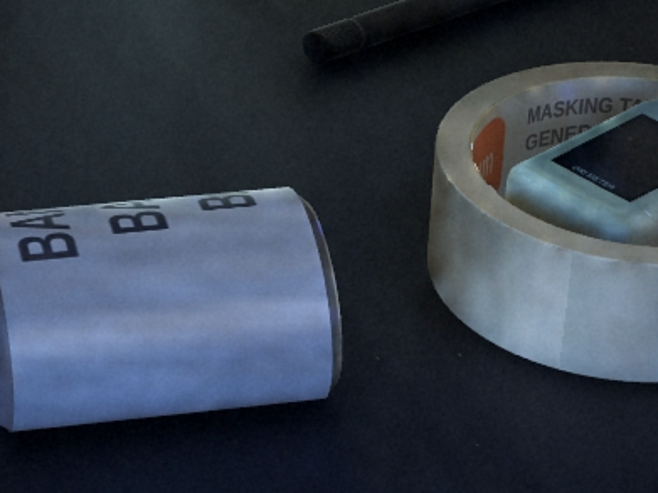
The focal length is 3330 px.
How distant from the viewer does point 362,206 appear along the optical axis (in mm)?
798

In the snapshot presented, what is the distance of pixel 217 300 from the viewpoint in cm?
69.6

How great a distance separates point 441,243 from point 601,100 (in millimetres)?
66

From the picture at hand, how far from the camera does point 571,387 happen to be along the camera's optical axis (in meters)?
0.736

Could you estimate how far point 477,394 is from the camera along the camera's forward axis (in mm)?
732

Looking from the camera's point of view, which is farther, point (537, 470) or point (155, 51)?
point (155, 51)

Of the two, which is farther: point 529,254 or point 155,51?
point 155,51

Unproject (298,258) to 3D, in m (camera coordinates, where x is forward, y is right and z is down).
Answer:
(0.701, -0.006, 0.002)

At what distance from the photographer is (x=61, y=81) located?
84.4 cm

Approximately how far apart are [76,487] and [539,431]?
0.102 m

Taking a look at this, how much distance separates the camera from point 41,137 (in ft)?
2.690

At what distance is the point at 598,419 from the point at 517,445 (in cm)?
2.1

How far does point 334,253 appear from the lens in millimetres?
780

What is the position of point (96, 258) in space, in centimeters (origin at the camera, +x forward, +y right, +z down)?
(69.4, -4.8, 0.2)

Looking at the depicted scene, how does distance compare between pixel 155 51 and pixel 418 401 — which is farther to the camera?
pixel 155 51

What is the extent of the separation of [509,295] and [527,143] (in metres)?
0.067

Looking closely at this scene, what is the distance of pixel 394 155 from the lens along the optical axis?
2.689 ft
